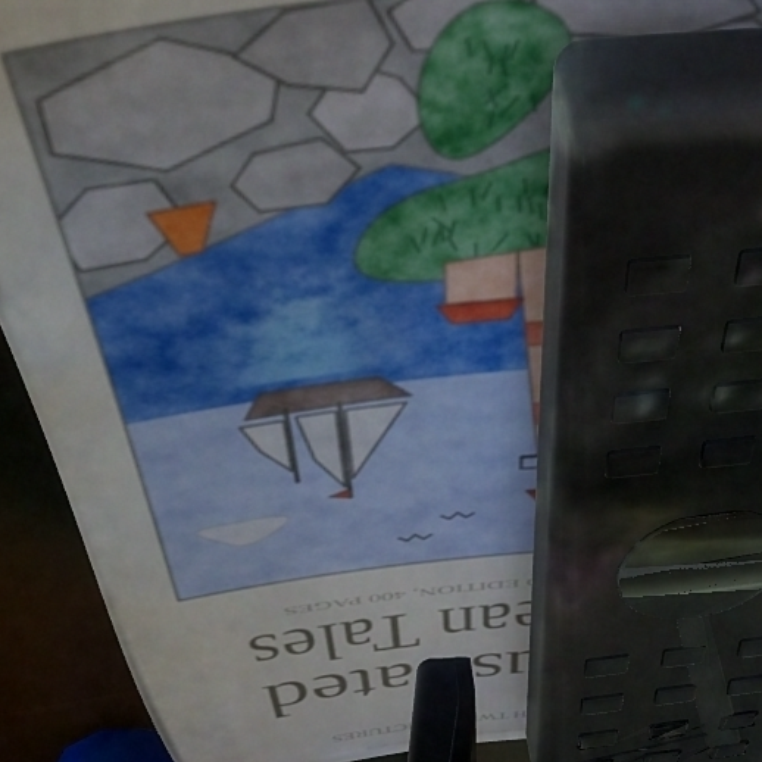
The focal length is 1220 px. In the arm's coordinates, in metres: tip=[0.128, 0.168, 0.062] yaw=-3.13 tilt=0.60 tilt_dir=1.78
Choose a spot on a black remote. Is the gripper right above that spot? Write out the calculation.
Black remote: at (671, 631)
Where the gripper would land: (642, 507)
Gap right in the picture: about 0.009 m
Gap up in the picture: about -0.036 m
Picture right, in the arm's axes = (cos(yaw), sin(yaw)) = (cos(-3.13), sin(-3.13)) = (-1.000, -0.012)
Picture up, in the arm's axes = (-sin(yaw), cos(yaw)) = (0.012, -1.000)
Move = gap right * picture right + gap up * picture up = 0.009 * (-1.000, -0.012) + (-0.036) * (0.012, -1.000) = (-0.009, 0.036) m
Target = tip + move = (0.128, 0.168) + (-0.009, 0.036) = (0.119, 0.204) m
Length of the move = sqrt((-0.009)^2 + 0.036^2) = 0.037 m
Lined up (within 0.02 m)? 0.037 >= 0.02, so no
